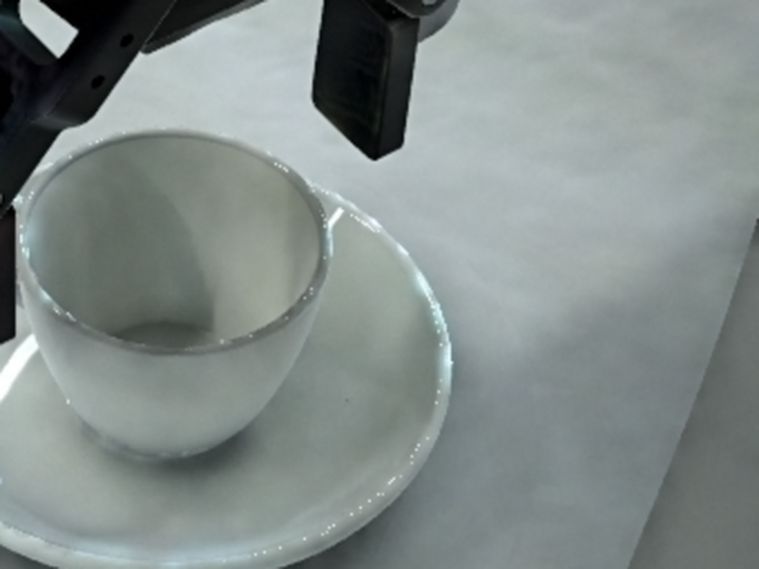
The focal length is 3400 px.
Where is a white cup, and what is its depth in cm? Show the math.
Pixel: (193, 338)
Opposite edges: (107, 136), (253, 419)
Apparent span = sqrt((253 - 107)^2 + (419 - 136)^2) = 318 px
Actual span ≈ 6.5 cm
Distance from the camera = focal length * actual span / apparent span = 3400 * 6.5 / 318 = 69.5 cm
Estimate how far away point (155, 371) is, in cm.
65.8
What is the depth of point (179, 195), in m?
0.704
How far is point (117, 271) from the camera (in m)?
0.712
